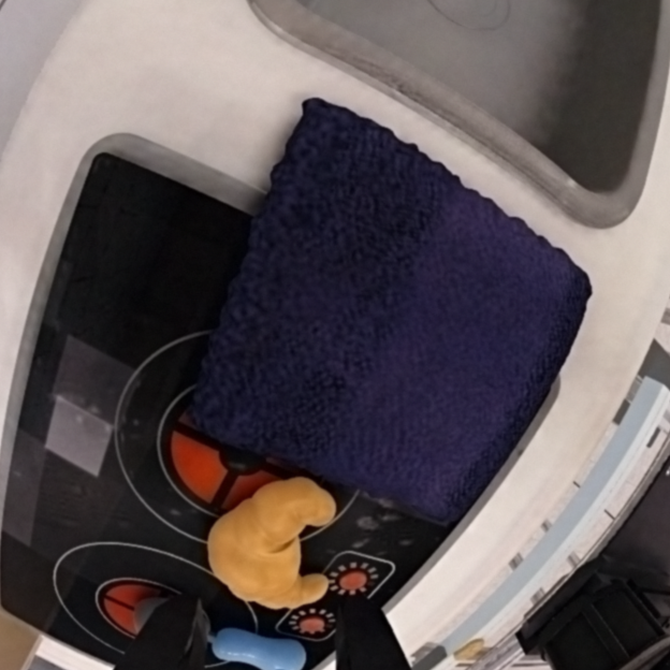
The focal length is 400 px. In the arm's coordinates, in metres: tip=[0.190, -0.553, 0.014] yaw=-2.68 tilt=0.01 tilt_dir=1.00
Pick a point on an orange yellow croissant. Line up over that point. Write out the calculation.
Orange yellow croissant: at (265, 528)
Spot straight below the gripper: (270, 568)
Gap right in the picture ≈ -0.001 m
Gap up in the picture ≈ 0.016 m
Picture right, in the arm's axes = (cos(yaw), sin(yaw)) = (cos(-2.68), sin(-2.68)) = (-0.895, -0.445)
Picture up, in the arm's axes = (-sin(yaw), cos(yaw)) = (0.445, -0.895)
Move = gap right · picture right + gap up · picture up = -0.001 · (-0.895, -0.445) + 0.016 · (0.445, -0.895) = (0.008, -0.014) m
New position = tip + move = (0.190, -0.553) + (0.008, -0.014) = (0.198, -0.567) m
Distance to move = √(0.008² + (-0.014)²) = 0.016 m
Lined up before the move (within 0.02 m)? 0.016 < 0.02, so yes
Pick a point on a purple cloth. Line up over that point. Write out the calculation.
Purple cloth: at (345, 369)
Spot straight below the gripper: (270, 568)
Gap right in the picture ≈ 0.022 m
Gap up in the picture ≈ 0.069 m
Picture right, in the arm's axes = (cos(yaw), sin(yaw)) = (cos(-2.68), sin(-2.68)) = (-0.895, -0.445)
Picture up, in the arm's axes = (-sin(yaw), cos(yaw)) = (0.445, -0.895)
Move = gap right · picture right + gap up · picture up = 0.022 · (-0.895, -0.445) + 0.069 · (0.445, -0.895) = (0.011, -0.072) m
New position = tip + move = (0.190, -0.553) + (0.011, -0.072) = (0.201, -0.625) m
Distance to move = √(0.011² + (-0.072)²) = 0.073 m
Lined up before the move (within 0.02 m)? 0.073 ≥ 0.02, so no
